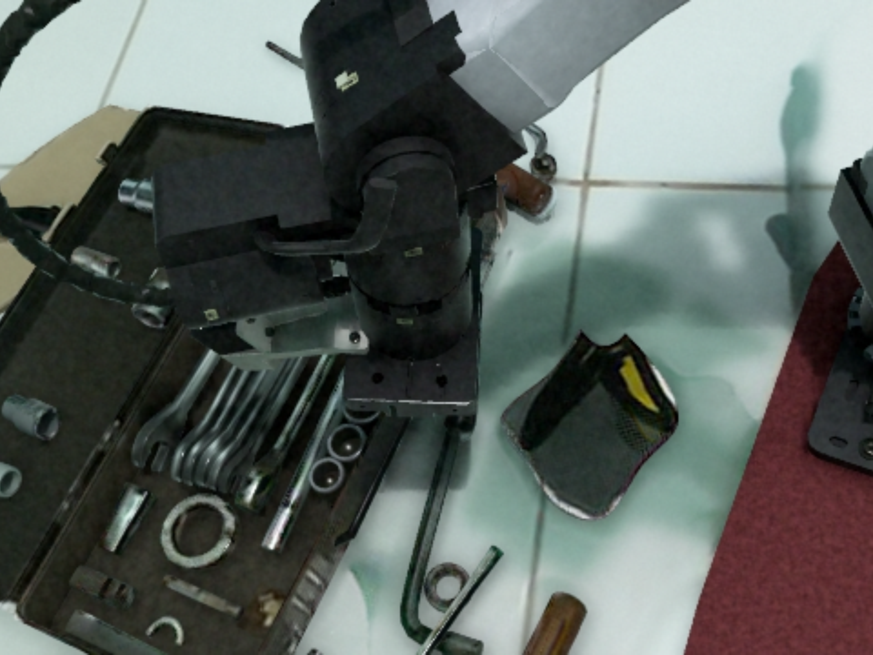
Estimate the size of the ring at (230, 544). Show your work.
Physical size ≈ 5.0 cm
Opposite edges: (172, 562), (229, 505)
Size in pixels = √((229 − 172)² + (562 − 505)²) = 81 px
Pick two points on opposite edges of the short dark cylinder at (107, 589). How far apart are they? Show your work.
Physical size ≈ 4.5 cm
Opposite edges: (72, 574), (134, 601)
Size in pixels = √((134 − 72)² + (601 − 574)²) = 68 px
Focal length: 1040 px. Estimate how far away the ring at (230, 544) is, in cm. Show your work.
Distance = focal length × physical size / size in pixels = 1040 × 5.0 / 81 = 64.2 cm
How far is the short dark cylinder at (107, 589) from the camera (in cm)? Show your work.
Distance = focal length × physical size / size in pixels = 1040 × 4.5 / 68 = 68.8 cm
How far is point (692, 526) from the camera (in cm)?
62.9
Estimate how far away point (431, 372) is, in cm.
50.0
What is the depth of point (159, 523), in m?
0.70
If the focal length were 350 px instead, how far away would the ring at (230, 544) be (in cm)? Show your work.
Distance = focal length × physical size / size in pixels = 350 × 5.0 / 81 = 21.6 cm
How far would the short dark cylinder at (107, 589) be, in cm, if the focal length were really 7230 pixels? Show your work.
Distance = focal length × physical size / size in pixels = 7230 × 4.5 / 68 = 478.5 cm
